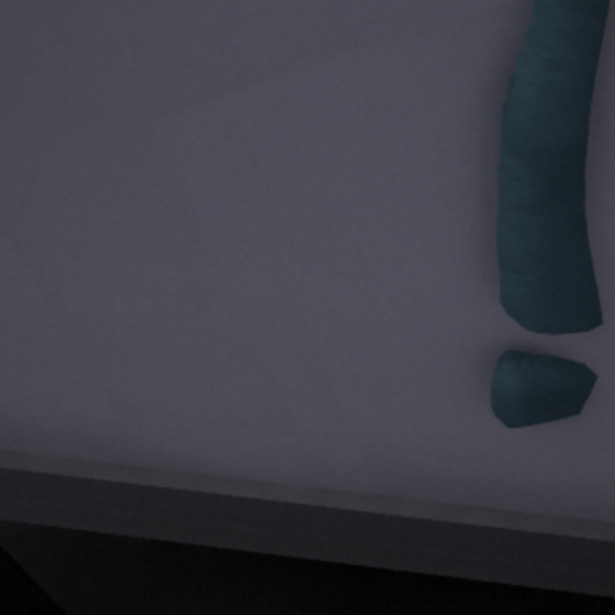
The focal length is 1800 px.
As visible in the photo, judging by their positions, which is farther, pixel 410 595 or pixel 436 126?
pixel 410 595

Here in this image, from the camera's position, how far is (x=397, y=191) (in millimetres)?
483

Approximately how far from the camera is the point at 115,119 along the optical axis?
47.9cm

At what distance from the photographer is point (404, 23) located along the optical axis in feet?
1.356

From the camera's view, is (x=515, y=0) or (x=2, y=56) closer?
(x=515, y=0)

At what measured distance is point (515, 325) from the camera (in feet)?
1.778

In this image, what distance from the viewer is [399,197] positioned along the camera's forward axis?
486mm

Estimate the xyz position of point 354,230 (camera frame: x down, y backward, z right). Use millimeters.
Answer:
(-22, -508, 13)

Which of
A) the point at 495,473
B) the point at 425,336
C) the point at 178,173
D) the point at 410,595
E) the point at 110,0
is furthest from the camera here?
the point at 410,595

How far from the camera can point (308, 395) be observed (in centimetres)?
62.3

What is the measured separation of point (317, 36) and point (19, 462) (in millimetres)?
353

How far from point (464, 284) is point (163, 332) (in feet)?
0.393

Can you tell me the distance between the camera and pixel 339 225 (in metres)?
0.507

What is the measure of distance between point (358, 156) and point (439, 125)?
30 mm

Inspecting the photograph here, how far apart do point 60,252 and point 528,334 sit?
146 mm

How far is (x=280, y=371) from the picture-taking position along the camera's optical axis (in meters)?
0.609

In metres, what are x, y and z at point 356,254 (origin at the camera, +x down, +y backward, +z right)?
(-0.015, -0.521, 0.014)
